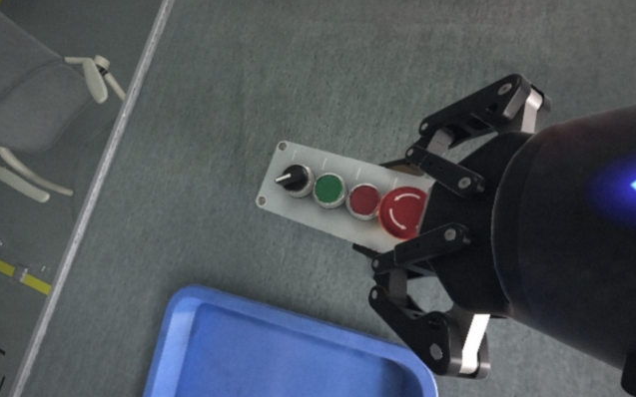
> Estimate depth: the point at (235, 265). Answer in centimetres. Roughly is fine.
29 cm, roughly.
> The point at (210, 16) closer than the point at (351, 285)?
Nope.
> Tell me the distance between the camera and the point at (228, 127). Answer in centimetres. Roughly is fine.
It's roughly 33 cm from the lens.
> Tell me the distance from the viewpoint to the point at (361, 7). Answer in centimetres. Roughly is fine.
32 cm.
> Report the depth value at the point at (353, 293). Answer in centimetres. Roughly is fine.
Close to 26 cm.
